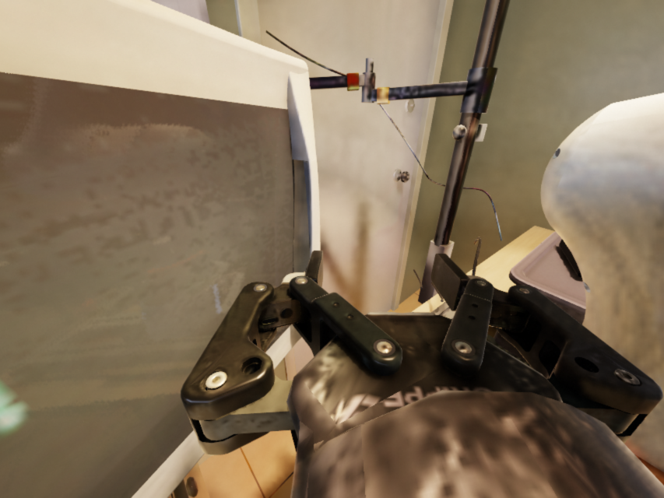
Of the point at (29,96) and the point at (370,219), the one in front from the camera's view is the point at (29,96).
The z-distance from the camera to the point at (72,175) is 98 millimeters.
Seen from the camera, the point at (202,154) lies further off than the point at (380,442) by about 100 millimeters.
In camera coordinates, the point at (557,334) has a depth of 85 millimeters.
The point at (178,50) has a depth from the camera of 120 millimeters.
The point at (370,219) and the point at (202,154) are 1053 millimeters apart.
